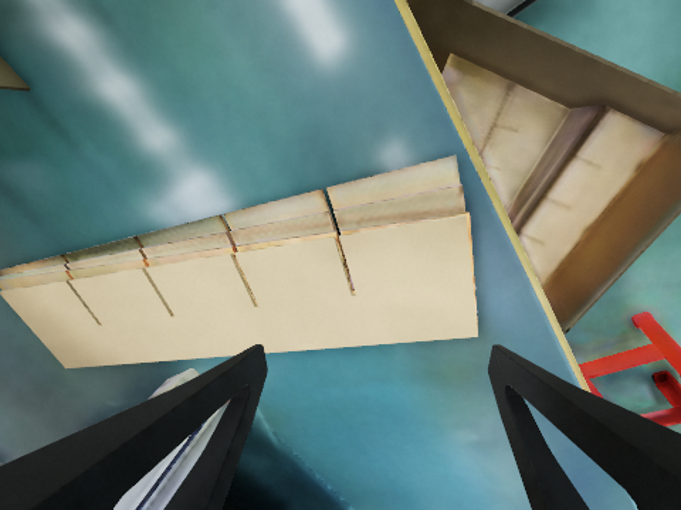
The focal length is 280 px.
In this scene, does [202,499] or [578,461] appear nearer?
[202,499]

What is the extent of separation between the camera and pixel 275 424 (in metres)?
0.333

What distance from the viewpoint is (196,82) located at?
0.194m

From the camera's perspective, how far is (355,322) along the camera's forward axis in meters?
0.223

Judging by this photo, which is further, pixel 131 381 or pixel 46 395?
pixel 46 395

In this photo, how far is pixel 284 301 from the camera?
0.765 feet

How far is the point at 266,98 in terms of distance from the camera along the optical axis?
0.606 feet

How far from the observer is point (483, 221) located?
0.573 feet

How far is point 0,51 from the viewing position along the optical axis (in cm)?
22.5

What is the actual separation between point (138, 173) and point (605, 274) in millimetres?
641

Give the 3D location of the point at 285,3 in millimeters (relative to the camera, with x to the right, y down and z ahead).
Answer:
(-27, -140, 160)

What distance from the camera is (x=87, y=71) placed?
0.698 feet

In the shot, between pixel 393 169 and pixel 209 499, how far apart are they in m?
0.172

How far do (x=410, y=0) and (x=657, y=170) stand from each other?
486 millimetres

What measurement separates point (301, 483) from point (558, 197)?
63.0 centimetres

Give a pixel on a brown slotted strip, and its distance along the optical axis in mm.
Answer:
[407,281], 194 mm

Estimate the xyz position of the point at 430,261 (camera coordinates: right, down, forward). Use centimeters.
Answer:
(6.5, 0.4, 18.3)

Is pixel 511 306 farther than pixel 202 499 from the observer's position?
Yes
